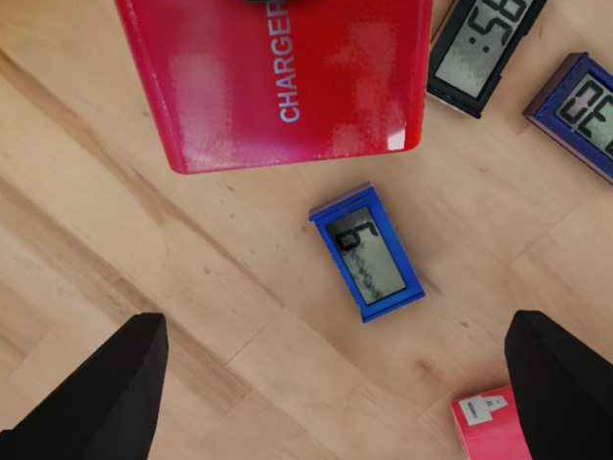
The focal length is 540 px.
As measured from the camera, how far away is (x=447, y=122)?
254mm

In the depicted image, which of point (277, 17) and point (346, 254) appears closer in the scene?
point (277, 17)

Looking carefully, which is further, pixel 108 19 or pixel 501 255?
pixel 501 255

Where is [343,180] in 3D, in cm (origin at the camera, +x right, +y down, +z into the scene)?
(1.8, -2.4, 26.2)

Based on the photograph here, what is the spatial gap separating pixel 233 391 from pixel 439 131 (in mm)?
174

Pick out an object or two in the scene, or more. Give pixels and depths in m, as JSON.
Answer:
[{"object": "blue digital timer", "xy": [357, 242], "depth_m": 0.257}]

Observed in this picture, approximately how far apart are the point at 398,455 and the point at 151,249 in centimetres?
17.8

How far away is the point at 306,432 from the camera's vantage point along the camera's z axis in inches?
11.89

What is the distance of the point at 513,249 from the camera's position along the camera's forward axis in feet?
0.889

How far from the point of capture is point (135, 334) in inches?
3.36

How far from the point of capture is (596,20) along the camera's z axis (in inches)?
9.49

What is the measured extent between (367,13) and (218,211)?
0.202 m

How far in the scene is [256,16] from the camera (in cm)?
7.3

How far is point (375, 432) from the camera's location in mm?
301

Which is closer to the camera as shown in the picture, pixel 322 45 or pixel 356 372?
pixel 322 45

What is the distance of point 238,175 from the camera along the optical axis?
10.34 inches

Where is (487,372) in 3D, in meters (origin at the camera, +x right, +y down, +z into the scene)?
(0.097, 0.076, 0.290)

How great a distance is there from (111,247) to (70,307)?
0.041m
